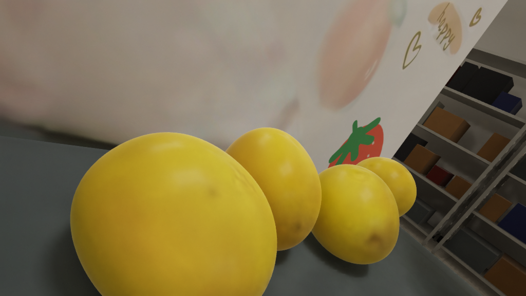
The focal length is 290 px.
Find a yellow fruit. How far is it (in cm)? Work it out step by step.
Pixel: (199, 200)
Opposite edges: (70, 214), (272, 214)
Apparent size = 272 - 70 = 202 px
True size: about 7.7 cm
Distance from the camera = focal length * true size / apparent size = 290 * 7.7 / 202 = 11.1 cm
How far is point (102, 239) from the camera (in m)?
0.097
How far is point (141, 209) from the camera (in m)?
0.098
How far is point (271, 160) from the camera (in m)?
0.175
